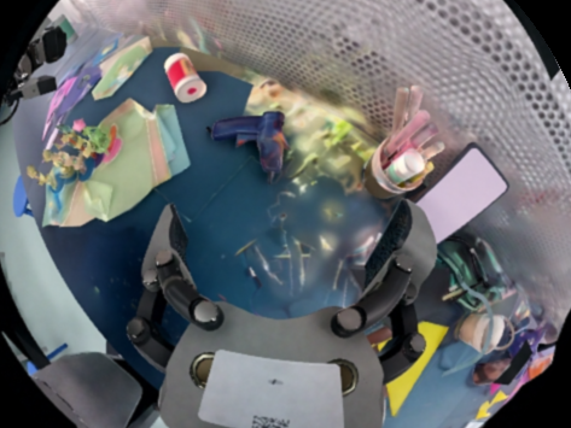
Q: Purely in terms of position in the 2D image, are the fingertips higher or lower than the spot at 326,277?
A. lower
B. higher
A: B
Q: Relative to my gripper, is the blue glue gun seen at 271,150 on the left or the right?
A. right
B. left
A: B
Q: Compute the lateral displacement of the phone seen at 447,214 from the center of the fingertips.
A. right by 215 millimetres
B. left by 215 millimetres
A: A
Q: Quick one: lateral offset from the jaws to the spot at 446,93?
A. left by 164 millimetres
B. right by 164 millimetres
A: B
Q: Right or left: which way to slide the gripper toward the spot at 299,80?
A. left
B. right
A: B
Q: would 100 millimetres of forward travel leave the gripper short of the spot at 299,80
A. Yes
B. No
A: A
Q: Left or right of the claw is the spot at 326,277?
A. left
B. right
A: B
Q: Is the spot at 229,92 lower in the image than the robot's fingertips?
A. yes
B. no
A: B
